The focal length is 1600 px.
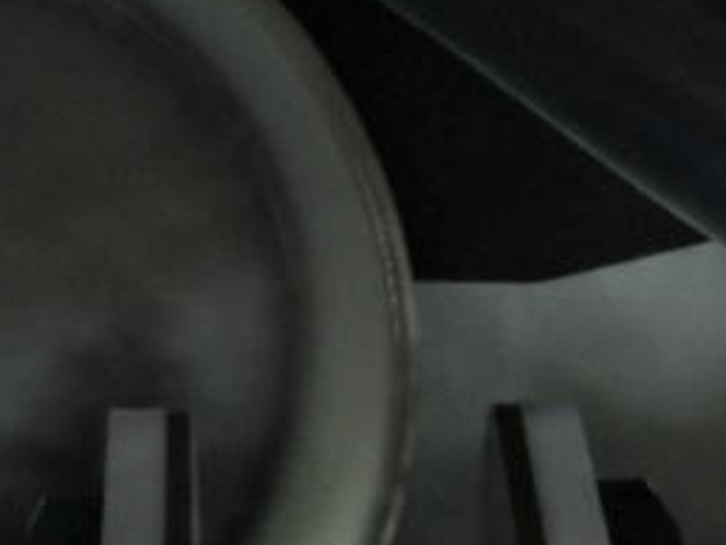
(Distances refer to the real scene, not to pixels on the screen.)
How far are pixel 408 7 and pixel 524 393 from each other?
0.050 metres

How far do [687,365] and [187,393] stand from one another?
0.053 metres

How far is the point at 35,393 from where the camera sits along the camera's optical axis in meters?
0.157

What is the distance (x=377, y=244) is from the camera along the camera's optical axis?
0.139 metres

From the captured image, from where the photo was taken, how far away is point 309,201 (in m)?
0.152

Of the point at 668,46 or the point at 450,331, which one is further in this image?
the point at 450,331

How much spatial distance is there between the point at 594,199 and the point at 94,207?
51mm

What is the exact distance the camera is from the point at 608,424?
0.170 metres

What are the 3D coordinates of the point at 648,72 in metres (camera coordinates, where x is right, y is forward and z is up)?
(0.023, 0.131, 0.016)

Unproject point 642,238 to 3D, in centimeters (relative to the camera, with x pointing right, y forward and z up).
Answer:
(2.9, 16.8, 0.4)

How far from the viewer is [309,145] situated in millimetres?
145

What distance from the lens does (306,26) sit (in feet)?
0.528

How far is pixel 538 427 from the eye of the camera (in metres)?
0.128

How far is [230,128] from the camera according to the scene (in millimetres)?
157

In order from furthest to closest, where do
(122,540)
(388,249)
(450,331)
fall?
(450,331) → (388,249) → (122,540)

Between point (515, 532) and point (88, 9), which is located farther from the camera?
point (88, 9)
